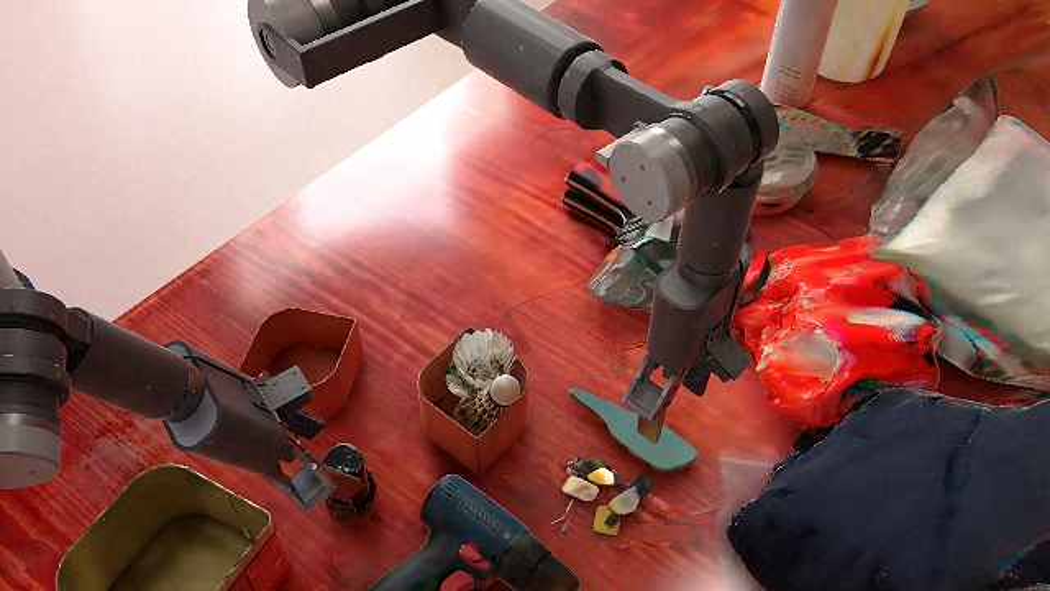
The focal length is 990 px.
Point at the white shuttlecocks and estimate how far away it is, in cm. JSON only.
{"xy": [494, 343], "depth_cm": 97.2}
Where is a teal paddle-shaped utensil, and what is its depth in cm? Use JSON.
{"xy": [642, 447], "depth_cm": 95.8}
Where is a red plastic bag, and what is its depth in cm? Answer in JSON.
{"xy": [834, 325], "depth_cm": 98.4}
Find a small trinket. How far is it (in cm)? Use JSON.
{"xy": [604, 476], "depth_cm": 94.8}
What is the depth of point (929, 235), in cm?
108.8
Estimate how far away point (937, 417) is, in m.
0.903
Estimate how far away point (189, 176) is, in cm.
233.7
